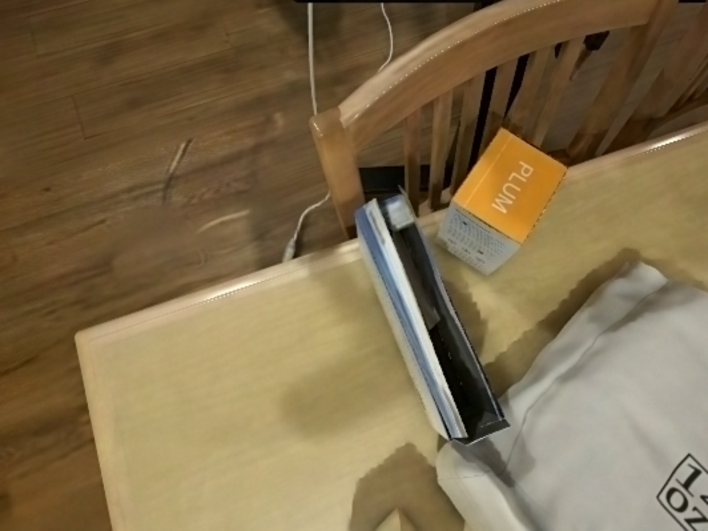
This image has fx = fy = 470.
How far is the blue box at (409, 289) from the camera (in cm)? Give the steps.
Actual span ~ 19.5 cm
Edges: (369, 201), (477, 440)
Span in the image = sqrt((477 - 369)**2 + (440 - 201)**2) = 262 px
Depth = focal length * actual span / span in the image = 470 * 19.5 / 262 = 35.0 cm
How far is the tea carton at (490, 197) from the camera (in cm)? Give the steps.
Actual span ~ 7.1 cm
Edges: (464, 180), (534, 225)
Span in the image = sqrt((534 - 464)**2 + (225 - 180)**2) = 83 px
Depth = focal length * actual span / span in the image = 470 * 7.1 / 83 = 40.2 cm
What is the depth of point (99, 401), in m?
0.46
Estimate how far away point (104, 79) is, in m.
1.37
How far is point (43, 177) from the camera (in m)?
1.28
